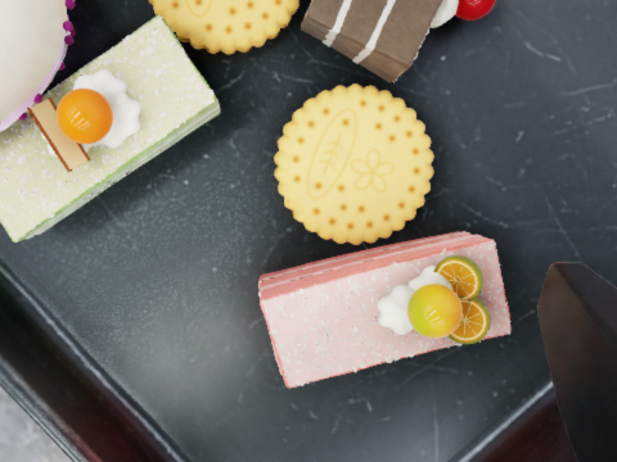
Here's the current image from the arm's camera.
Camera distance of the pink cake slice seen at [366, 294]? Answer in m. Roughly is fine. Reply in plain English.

The pink cake slice seen at [366, 294] lies at roughly 0.20 metres from the camera.

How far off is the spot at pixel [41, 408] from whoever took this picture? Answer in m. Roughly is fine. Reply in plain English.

The camera sees the spot at pixel [41, 408] at a depth of 0.20 metres.

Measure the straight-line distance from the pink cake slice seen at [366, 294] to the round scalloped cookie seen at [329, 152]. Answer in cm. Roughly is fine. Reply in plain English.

The pink cake slice seen at [366, 294] and the round scalloped cookie seen at [329, 152] sit about 5 centimetres from each other.

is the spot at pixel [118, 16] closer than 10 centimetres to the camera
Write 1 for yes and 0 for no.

0

